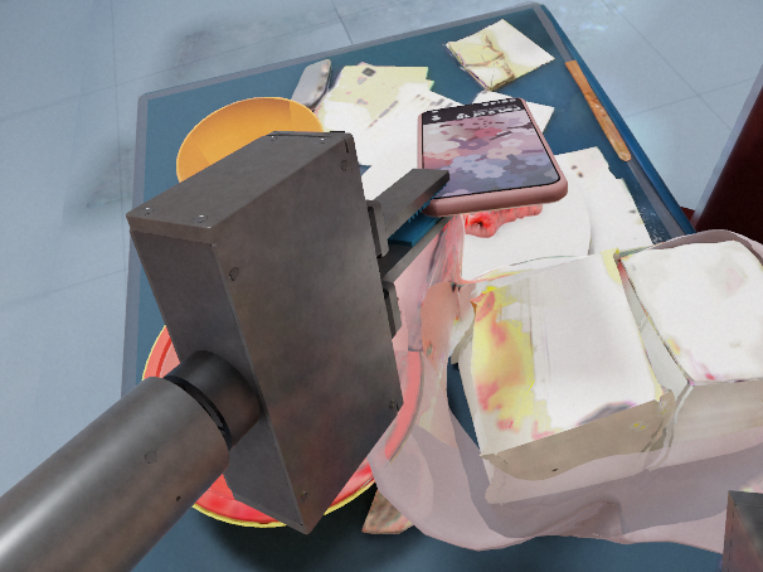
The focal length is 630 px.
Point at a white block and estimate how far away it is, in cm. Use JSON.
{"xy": [722, 306], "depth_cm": 45.7}
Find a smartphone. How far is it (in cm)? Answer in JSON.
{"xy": [475, 151], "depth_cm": 38.6}
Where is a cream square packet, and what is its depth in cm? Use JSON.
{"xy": [492, 58], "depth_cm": 81.3}
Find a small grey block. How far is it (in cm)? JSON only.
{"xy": [307, 93], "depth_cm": 82.0}
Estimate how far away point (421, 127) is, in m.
0.446
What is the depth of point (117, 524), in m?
0.182
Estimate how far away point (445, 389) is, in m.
0.555
